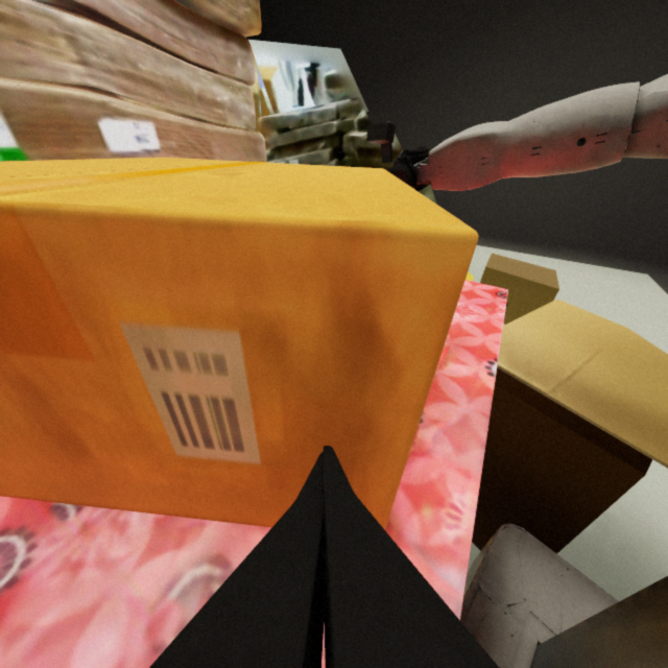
what depth is the surface at (x=374, y=142) at
A. 87.1 centimetres B. 28.5 centimetres C. 49.8 centimetres D. 152.1 centimetres
C
What's the range from the camera to the surface at (x=174, y=144)?
A. 59.8 centimetres B. 20.9 centimetres C. 35.4 centimetres
A
Determine whether the surface at (x=80, y=420) is positioned farther from the camera than the surface at (x=667, y=79).
A. Yes B. No
B
How far off is the surface at (x=268, y=522) from whoever took this picture?
A. 12.2 centimetres B. 21.4 centimetres
B
Depth of the surface at (x=481, y=587) from the viewer?
A. 59.2 centimetres B. 228.2 centimetres C. 92.8 centimetres D. 145.5 centimetres
A
